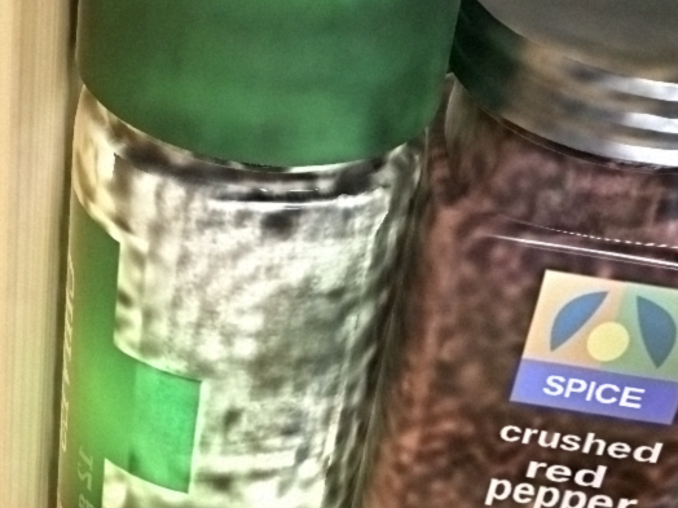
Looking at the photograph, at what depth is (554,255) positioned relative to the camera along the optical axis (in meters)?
0.17

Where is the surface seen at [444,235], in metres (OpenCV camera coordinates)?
(0.012, -0.002, 0.170)

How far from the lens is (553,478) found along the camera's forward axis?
7.43 inches

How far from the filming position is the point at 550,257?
0.17 m

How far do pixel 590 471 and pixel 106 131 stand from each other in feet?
0.25

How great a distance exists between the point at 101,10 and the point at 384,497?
7.7 centimetres

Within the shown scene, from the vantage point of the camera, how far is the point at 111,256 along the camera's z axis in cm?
17.4

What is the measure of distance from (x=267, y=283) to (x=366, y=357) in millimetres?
25

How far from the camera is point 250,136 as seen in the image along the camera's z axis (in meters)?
0.16

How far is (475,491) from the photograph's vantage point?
19.1cm

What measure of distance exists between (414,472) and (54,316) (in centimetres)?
5.2

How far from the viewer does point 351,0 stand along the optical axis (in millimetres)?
149

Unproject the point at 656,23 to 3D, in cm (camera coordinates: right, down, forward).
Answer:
(3.7, -2.7, 16.7)

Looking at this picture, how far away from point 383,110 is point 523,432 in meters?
0.05

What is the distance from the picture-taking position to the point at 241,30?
0.491 feet

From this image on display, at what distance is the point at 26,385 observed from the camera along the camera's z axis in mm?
165

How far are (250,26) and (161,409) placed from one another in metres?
0.06

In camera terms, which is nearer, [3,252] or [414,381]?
[3,252]

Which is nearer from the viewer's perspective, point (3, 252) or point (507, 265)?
point (3, 252)

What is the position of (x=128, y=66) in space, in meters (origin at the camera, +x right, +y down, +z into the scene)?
(-0.023, -0.021, 0.158)
